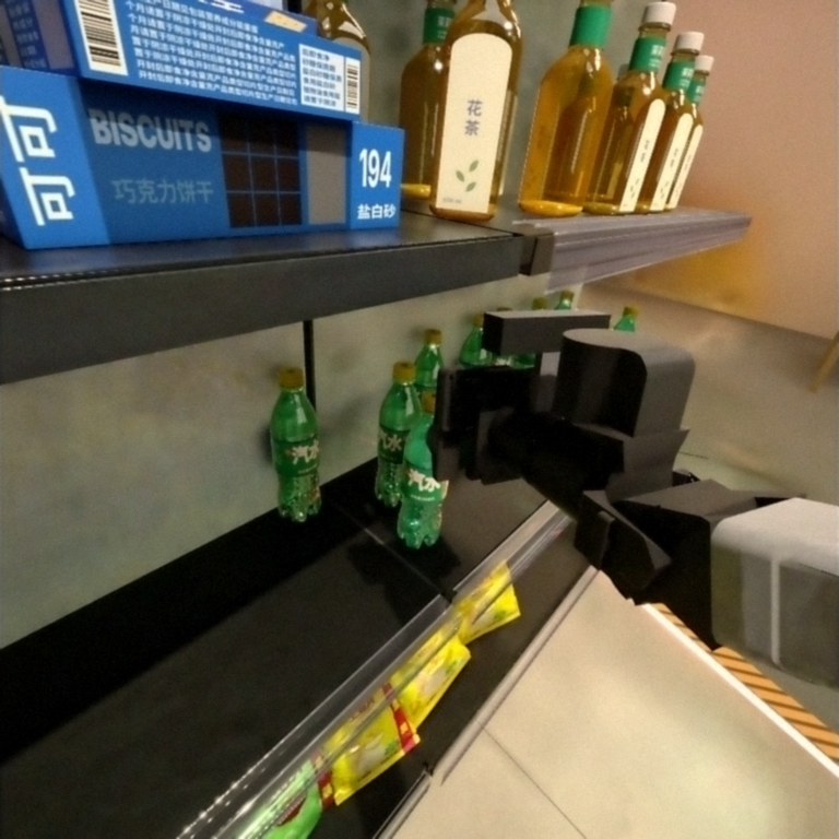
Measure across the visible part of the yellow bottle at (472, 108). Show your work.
Real size ≈ 5.5 cm
Edges: (438, 105), (512, 112)
Size in pixels = √((512 − 438)² + (112 − 105)²) = 74 px
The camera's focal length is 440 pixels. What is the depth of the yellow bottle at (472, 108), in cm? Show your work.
Distance from the camera = focal length × real size ÷ size in pixels = 440 × 5.5 ÷ 74 = 32.7 cm
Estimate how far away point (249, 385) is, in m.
0.538
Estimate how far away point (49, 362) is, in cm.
14.2
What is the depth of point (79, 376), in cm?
40.2
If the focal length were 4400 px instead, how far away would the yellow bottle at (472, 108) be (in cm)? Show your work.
Distance from the camera = focal length × real size ÷ size in pixels = 4400 × 5.5 ÷ 74 = 327.0 cm
